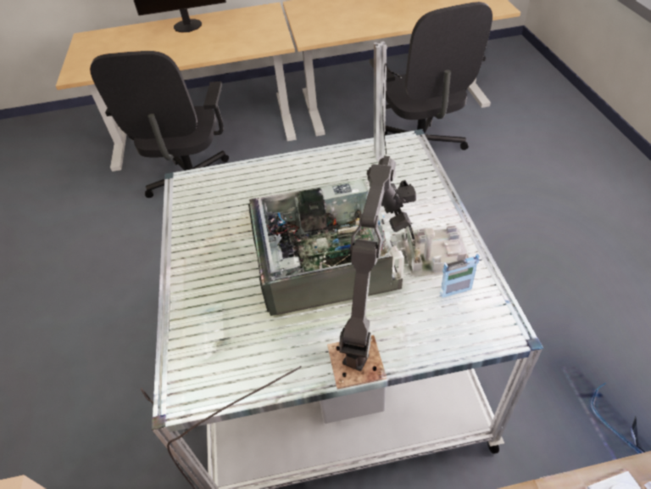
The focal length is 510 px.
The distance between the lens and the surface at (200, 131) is 3.12 meters.
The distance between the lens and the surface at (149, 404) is 2.43 meters.
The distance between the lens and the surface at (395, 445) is 2.07 meters.
